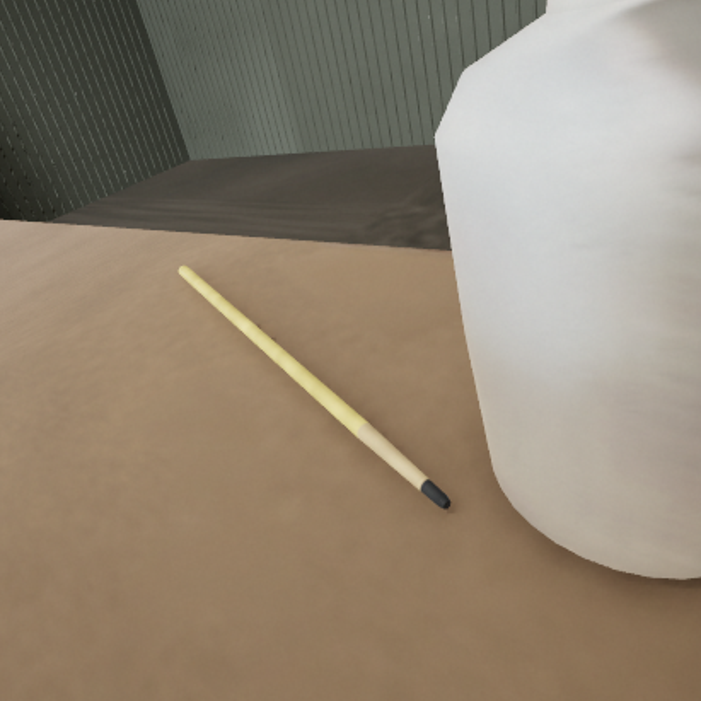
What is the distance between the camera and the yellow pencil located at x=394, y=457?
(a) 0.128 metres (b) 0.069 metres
a
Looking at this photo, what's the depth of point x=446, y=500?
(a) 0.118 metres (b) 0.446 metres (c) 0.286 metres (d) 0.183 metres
a
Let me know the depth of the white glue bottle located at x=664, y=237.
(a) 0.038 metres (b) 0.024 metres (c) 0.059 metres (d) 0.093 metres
c
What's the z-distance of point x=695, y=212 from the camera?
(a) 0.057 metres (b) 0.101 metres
a
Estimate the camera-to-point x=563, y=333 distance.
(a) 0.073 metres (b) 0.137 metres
a
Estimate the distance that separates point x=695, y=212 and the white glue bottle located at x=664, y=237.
0.004 metres
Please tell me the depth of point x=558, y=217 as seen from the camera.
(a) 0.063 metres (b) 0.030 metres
a
